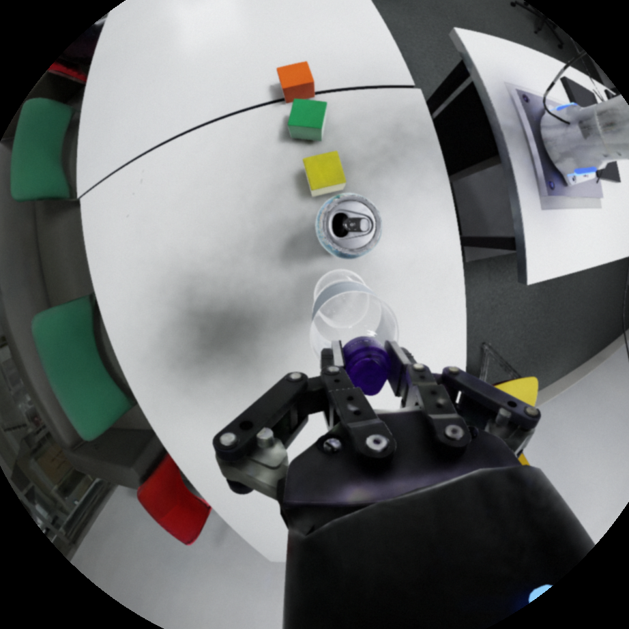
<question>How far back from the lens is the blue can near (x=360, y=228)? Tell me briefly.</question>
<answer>Estimated at 212 mm.</answer>
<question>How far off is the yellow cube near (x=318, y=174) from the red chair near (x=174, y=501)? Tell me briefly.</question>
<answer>The distance is about 1312 mm.</answer>
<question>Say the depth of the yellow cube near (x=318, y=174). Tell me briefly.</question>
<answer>Estimated at 301 mm.</answer>
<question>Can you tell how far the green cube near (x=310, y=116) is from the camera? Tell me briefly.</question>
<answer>It's 275 mm away.</answer>
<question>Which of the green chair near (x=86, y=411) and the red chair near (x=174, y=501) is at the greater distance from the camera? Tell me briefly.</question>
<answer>The red chair is the farther one.</answer>
